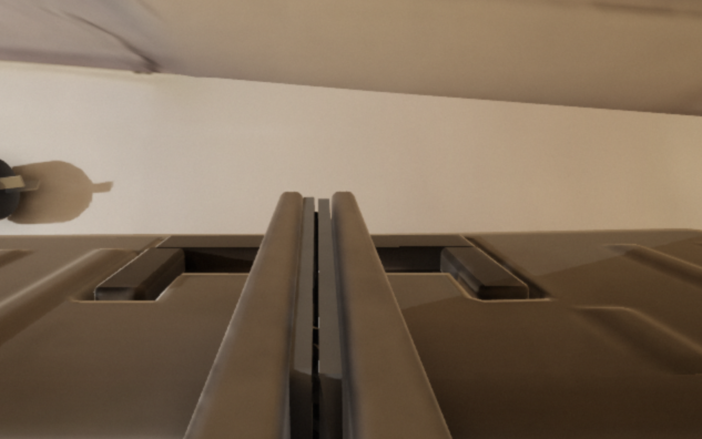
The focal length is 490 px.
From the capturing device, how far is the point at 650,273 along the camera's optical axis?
141 millimetres

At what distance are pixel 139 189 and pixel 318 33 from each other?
5.80 inches

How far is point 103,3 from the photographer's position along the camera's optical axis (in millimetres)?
245

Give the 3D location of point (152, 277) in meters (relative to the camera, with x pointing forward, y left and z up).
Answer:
(0.129, 0.053, -0.016)

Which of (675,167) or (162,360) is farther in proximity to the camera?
(675,167)

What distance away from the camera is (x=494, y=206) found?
320 millimetres

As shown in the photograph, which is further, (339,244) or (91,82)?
(91,82)

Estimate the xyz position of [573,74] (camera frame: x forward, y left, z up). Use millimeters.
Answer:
(299, -131, 85)

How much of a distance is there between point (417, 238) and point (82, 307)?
4.27 inches

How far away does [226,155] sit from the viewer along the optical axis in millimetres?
311

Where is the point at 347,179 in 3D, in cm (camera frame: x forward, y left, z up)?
(31.5, 0.2, 2.6)

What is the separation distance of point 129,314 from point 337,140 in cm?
22.6

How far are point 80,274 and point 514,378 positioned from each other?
11.4 cm

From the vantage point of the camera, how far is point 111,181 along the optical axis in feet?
1.00

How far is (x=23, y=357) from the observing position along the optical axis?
0.278 feet

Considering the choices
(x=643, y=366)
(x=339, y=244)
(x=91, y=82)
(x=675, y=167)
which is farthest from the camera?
(x=675, y=167)

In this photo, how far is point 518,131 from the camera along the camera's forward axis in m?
0.33

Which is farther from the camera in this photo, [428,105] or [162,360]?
[428,105]

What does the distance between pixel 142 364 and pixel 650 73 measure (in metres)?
0.31

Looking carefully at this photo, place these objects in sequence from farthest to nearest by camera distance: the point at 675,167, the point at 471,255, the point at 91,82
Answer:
the point at 675,167
the point at 91,82
the point at 471,255

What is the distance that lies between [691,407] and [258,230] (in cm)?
25.8

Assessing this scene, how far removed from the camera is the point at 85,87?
1.011 feet

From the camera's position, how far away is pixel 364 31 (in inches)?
10.26
